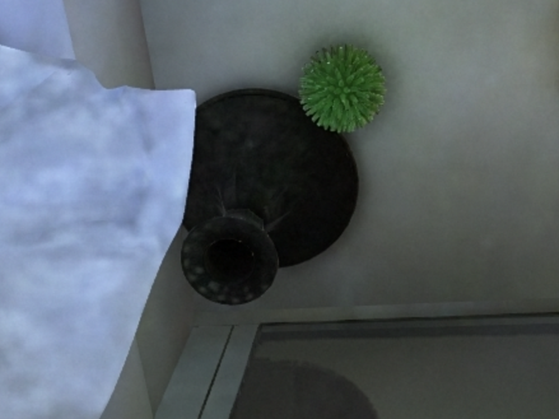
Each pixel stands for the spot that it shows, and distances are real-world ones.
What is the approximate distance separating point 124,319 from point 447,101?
0.767 feet

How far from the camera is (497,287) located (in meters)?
0.54

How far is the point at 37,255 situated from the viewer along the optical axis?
30.6 centimetres

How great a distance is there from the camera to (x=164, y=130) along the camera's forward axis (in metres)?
0.31

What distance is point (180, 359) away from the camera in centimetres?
53.0

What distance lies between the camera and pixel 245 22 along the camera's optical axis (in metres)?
0.50

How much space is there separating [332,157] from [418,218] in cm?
5.4

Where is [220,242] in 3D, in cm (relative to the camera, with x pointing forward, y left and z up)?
(47.6, 2.5, -1.5)

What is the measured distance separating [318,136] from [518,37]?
0.342 feet

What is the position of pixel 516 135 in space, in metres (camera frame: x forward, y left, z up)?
(0.505, -0.113, 0.035)

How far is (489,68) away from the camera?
0.49 m

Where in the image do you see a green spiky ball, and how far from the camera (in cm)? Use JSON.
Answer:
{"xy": [340, 101], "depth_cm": 47.8}

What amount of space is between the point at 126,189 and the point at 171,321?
0.22 m

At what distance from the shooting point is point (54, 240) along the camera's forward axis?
308 mm

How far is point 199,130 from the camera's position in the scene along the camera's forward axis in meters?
0.52
